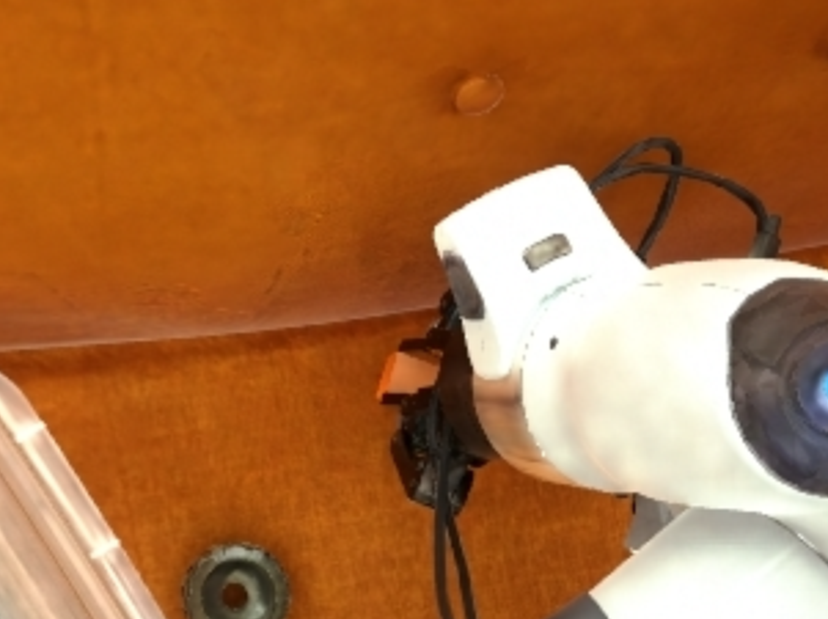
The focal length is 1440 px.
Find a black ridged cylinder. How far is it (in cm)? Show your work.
Location: (268, 570)
Edges: (178, 596), (291, 596)
Span in the image = 291 − 178 = 113 px
Real span ≈ 6.2 cm
Distance from the camera = focal length × real span / span in the image = 1440 × 6.2 / 113 = 79.0 cm
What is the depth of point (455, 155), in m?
0.663
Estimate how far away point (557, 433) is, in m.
0.551
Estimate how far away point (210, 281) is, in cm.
70.9
